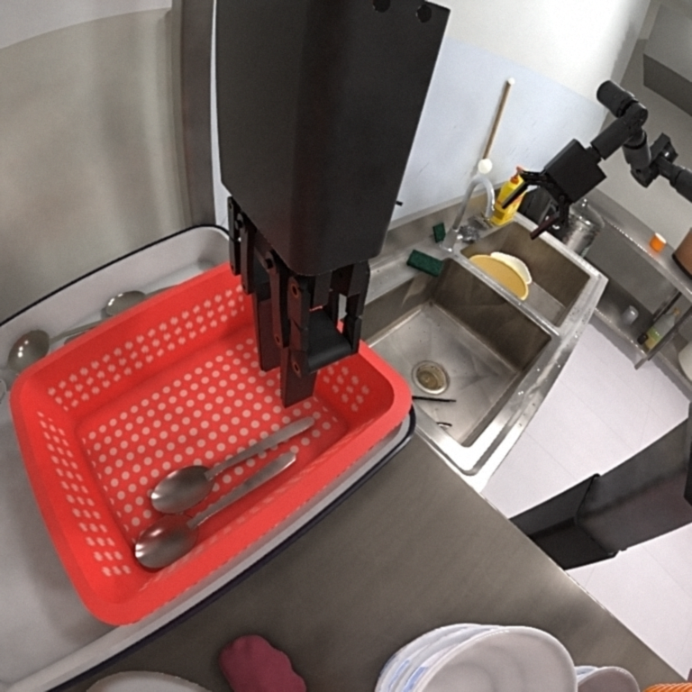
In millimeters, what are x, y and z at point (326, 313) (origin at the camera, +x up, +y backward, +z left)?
(17, -188, 10)

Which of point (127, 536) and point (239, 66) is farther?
point (127, 536)

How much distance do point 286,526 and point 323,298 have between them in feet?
0.578

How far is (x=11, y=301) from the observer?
35.3 centimetres

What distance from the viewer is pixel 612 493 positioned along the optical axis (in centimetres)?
53.0

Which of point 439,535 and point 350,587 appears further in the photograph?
point 439,535

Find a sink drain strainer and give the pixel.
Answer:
(433, 378)

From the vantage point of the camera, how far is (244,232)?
161 mm

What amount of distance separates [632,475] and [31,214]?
105.3 cm

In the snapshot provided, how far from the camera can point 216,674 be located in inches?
6.94

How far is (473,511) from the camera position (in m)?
0.293

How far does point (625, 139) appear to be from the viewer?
453 mm

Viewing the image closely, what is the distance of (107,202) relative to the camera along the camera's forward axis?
1.292ft

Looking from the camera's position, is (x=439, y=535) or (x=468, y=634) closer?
(x=468, y=634)

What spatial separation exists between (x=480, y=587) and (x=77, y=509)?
0.332 metres

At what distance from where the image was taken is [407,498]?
295 millimetres

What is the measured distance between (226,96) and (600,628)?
0.499 meters

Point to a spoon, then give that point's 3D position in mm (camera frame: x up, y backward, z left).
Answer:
(170,498), at (-124, -250, 142)

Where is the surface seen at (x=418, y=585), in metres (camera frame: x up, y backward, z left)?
(-0.197, -0.246, -0.060)
